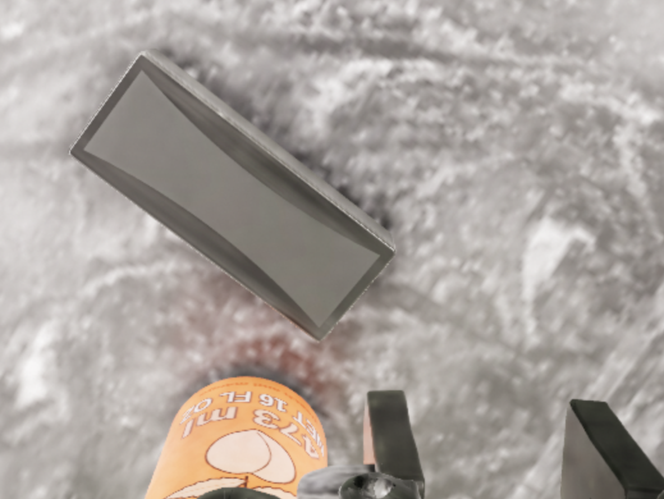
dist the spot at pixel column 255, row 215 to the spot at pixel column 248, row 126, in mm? 35
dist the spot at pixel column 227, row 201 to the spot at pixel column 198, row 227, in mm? 14
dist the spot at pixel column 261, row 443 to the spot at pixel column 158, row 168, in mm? 104
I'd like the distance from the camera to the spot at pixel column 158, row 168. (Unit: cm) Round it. 31
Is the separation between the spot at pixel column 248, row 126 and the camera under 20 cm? No
